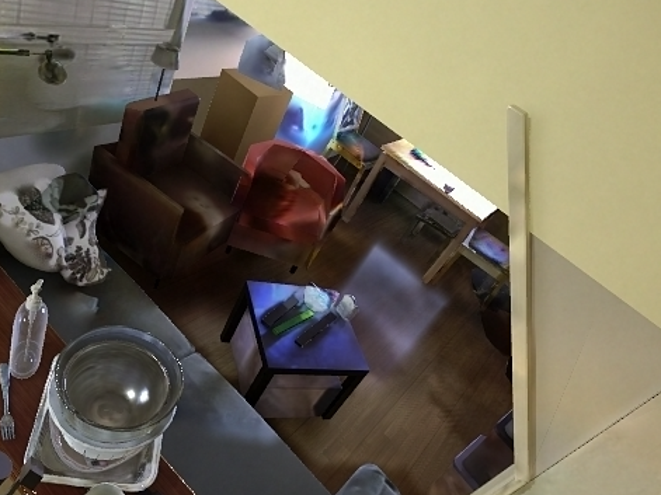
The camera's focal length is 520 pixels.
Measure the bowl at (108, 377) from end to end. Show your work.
Actual size ≈ 21.4 cm
Edge pixels: (62, 384), (169, 384)
Apparent size = 169 − 62 = 107 px
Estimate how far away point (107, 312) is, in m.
2.252
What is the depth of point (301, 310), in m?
2.727
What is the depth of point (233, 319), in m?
2.856
